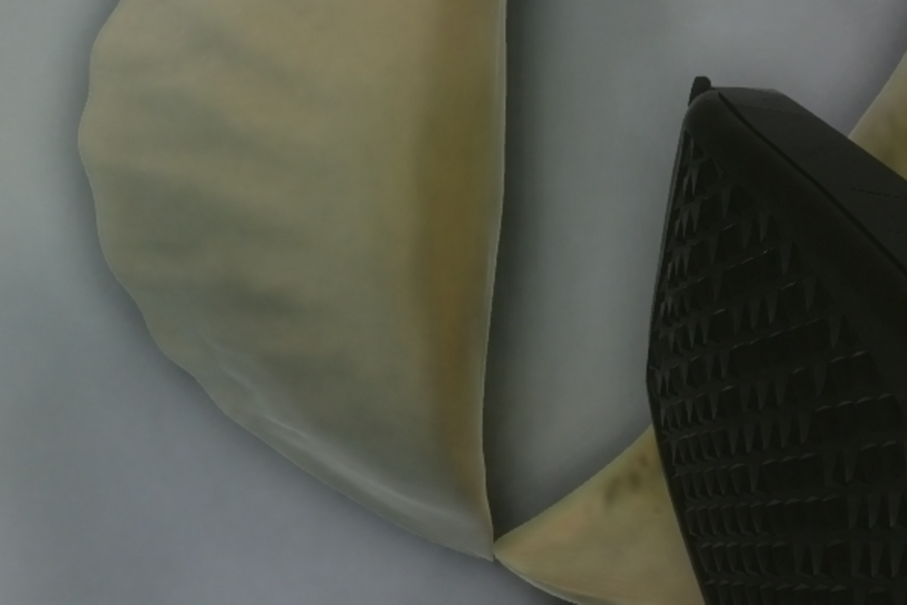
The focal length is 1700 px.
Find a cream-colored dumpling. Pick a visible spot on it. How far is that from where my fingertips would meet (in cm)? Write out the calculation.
Where the fingertips would meet: at (277, 214), depth ≈ 11.2 cm
Cream-colored dumpling: at (368, 51), depth ≈ 10.9 cm
Forward = object depth − fingertip depth = 10.9 − 11.2 = -0.3 cm
Right of the fingertips ≈ 0.6 cm
Down from the fingertips ≈ -1.1 cm
Distance = √(forward² + right² + down²) = √((-0.3)² + 0.6² + (-1.1)²) = 1.3 cm
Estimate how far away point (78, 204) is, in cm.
13.4
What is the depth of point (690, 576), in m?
0.120
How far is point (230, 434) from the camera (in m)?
0.136
